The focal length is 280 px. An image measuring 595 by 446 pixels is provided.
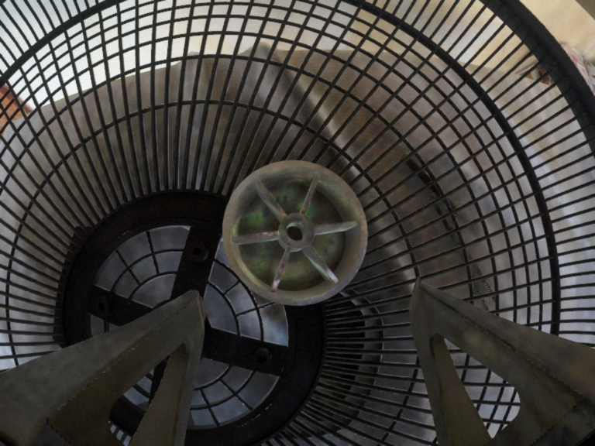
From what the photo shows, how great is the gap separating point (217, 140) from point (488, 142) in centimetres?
18.4

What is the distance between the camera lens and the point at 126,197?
4.55 inches

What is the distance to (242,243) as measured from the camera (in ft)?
0.36

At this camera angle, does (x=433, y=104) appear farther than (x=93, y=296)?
Yes

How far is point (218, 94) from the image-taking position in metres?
0.16

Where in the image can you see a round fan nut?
(276, 241)

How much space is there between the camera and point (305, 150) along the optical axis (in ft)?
0.41

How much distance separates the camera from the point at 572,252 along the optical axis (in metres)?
0.11

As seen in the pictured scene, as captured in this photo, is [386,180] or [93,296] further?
[386,180]

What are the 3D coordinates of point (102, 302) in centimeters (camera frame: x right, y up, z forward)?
(-8.4, -3.4, 9.9)

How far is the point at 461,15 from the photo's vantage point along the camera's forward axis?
0.356 ft

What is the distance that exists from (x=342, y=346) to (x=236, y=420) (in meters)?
0.06

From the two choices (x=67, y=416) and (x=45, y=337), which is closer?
(x=67, y=416)

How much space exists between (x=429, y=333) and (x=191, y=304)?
0.07m

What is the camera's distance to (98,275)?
10.5cm

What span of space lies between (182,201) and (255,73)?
0.330 feet

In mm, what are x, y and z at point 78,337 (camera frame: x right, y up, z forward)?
(-102, -53, 97)

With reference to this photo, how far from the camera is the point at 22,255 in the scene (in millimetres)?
130
